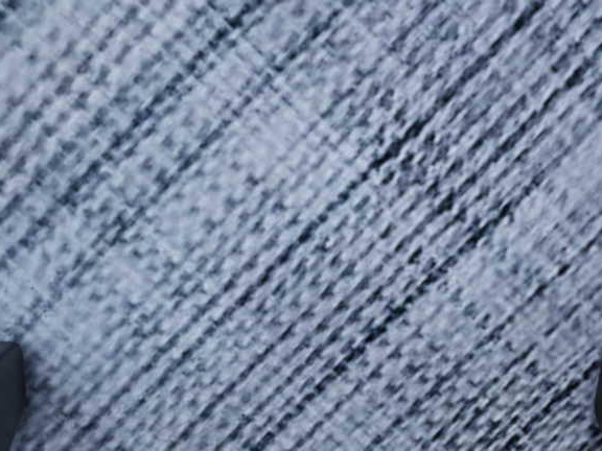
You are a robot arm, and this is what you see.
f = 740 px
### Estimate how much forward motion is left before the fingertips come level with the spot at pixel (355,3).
0.6 cm

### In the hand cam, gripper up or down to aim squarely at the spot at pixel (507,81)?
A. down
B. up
B.

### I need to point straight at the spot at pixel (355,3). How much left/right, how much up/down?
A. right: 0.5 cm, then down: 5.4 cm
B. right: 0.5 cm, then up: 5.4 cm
B.

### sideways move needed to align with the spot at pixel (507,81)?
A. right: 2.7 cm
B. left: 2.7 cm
A.

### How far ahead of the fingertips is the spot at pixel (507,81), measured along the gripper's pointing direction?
0.5 cm

